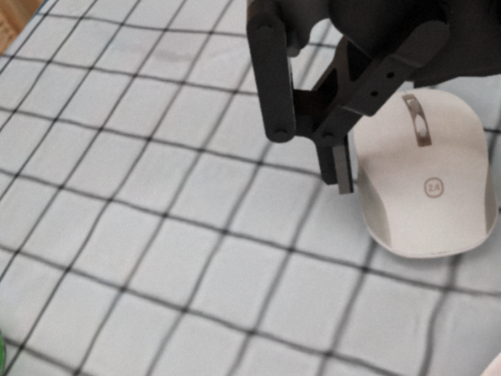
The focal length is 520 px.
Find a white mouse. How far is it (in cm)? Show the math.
Position in the image: (441, 178)
Endpoints: (358, 184), (489, 163)
Apparent span = √((489 - 358)² + (184 - 163)²) = 133 px
True span ≈ 5.8 cm
Depth = focal length · true span / apparent span = 520 · 5.8 / 133 = 22.7 cm
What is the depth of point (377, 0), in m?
0.156
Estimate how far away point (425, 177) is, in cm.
22.4
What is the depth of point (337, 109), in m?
0.194
